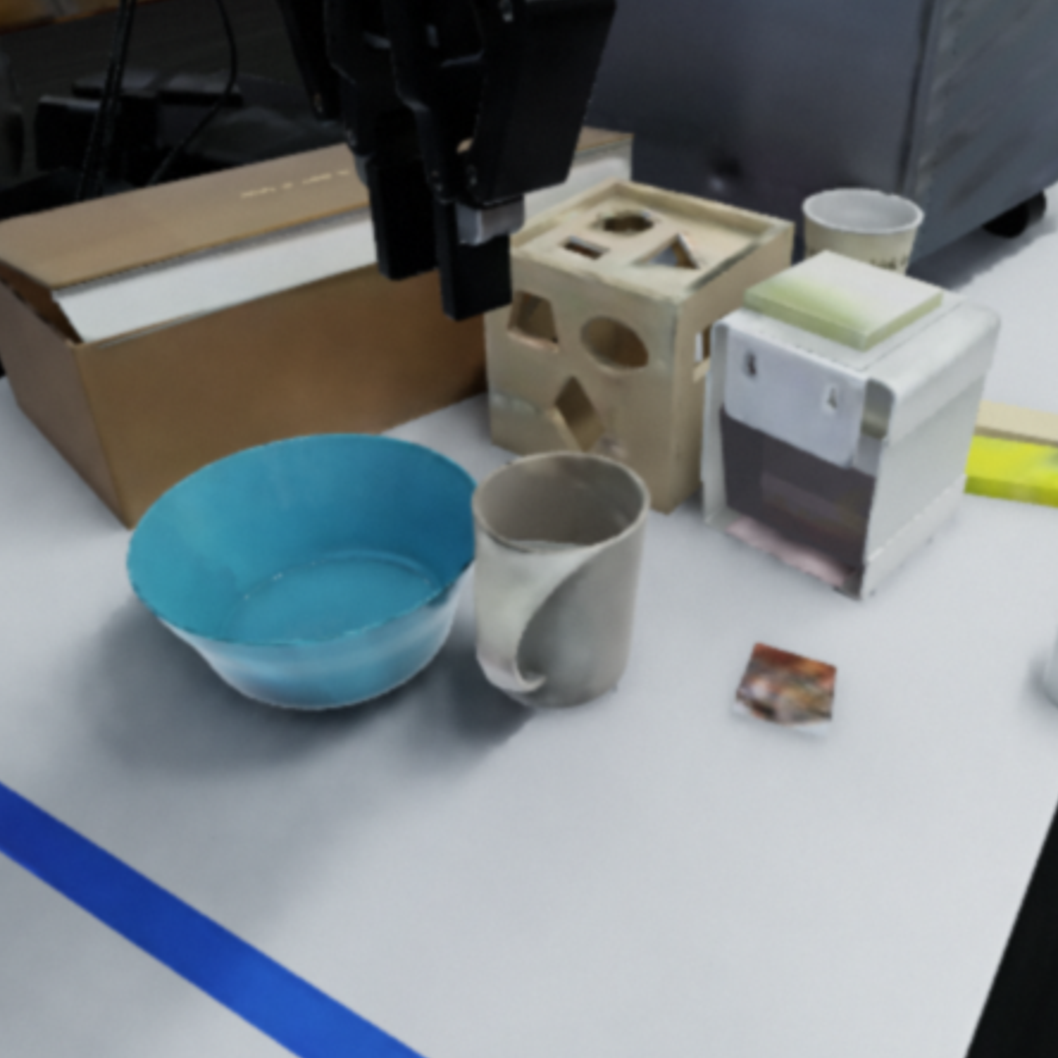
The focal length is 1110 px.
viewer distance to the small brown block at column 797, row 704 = 0.539m
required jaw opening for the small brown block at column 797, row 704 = 0.045m
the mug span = 0.126m
